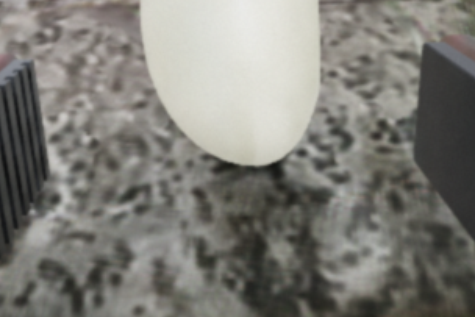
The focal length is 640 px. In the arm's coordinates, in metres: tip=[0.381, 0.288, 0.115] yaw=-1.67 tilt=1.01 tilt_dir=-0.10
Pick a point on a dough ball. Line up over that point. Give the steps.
Dough ball: at (221, 5)
Where the gripper would land: (232, 241)
Offset right in the image ≈ 0.000 m
Offset up in the image ≈ 0.020 m
Image right, in the arm's axes = (cos(yaw), sin(yaw)) = (cos(-1.67), sin(-1.67)) = (-0.099, -0.995)
Image up, in the arm's axes = (-sin(yaw), cos(yaw)) = (0.995, -0.099)
Move = offset right · image right + offset up · image up = 0.000 · (-0.099, -0.995) + 0.020 · (0.995, -0.099) = (0.020, -0.002) m
Target = tip + move = (0.381, 0.288) + (0.020, -0.002) = (0.401, 0.286) m
Distance to move = √(0.020² + (-0.002)²) = 0.02010 m
Already lined up (within 0.02 m)? 0.02010 ≥ 0.02, so no
